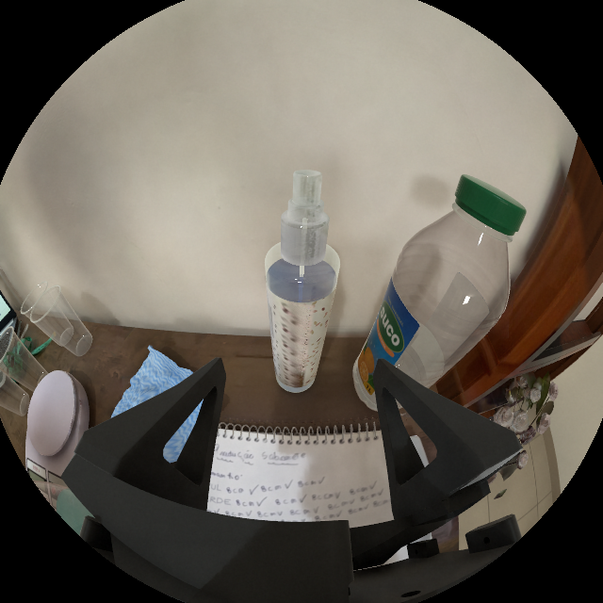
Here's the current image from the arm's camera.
Question: What two moves in the plane at right angles to the fingers would put the TCP in line with the large clear bottle at pixel (432, 282)?
[A] left 7 cm and down 4 cm
[B] right 7 cm and up 4 cm
[C] right 7 cm and down 4 cm
[D] left 7 cm and up 4 cm
Answer: [B]

Question: how far is the hand from the clear plastic cup at pixel (57, 307) at the finger tips
[A] 35 cm
[B] 17 cm
Answer: [A]

Question: Based on this wrist cam shot, is pixel (198, 243) left of where the TCP is now?
[A] Yes
[B] No
Answer: [A]

Question: Where does pixel (334, 119) sit laterally compared with the fingertips?
[A] left 3 cm
[B] right 3 cm
Answer: [B]

Question: Is pixel (84, 291) leftward or rightward of the gripper?
[A] left
[B] right
Answer: [A]

Question: How much should the claw move across and up or down to aim at the spray bottle at pixel (287, 282)?
[A] left 1 cm and down 3 cm
[B] left 1 cm and up 3 cm
Answer: [B]

